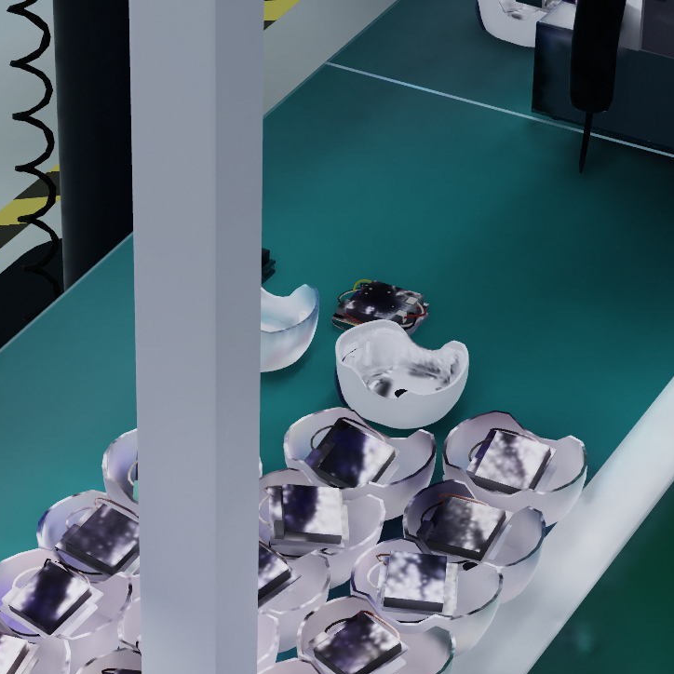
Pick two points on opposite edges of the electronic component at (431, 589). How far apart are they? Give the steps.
Physical span ≈ 9.1 cm
Endpoints: (361, 555), (492, 619)
Apparent span = √((492 - 361)² + (619 - 555)²) = 146 px
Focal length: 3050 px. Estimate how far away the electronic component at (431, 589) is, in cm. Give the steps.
Distance = focal length × physical span / apparent span = 3050 × 9.1 / 146 = 190.1 cm
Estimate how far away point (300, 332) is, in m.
2.037
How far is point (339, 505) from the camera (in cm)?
186.8
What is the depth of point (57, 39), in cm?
262.8
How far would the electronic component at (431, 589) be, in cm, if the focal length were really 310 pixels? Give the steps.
Distance = focal length × physical span / apparent span = 310 × 9.1 / 146 = 19.3 cm
